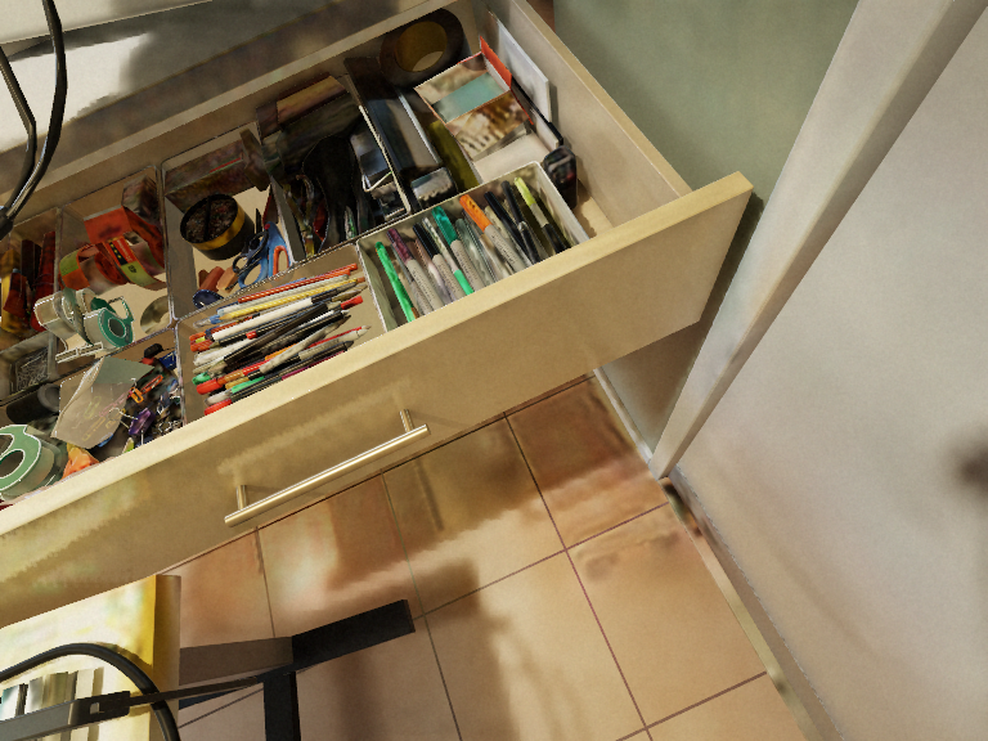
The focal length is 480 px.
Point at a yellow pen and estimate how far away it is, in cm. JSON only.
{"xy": [341, 279], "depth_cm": 54.9}
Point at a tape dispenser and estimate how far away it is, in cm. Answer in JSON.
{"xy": [34, 462], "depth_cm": 46.4}
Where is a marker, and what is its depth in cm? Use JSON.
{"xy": [434, 250], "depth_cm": 53.0}
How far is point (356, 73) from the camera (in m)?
0.638
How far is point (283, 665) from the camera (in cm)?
98.5
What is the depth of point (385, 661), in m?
1.068
